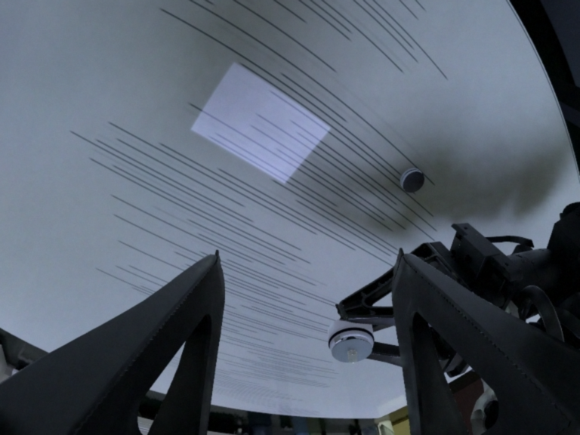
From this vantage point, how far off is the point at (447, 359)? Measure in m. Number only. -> 0.161
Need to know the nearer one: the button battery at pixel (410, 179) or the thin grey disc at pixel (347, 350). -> thin grey disc
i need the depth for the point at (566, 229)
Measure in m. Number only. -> 0.175
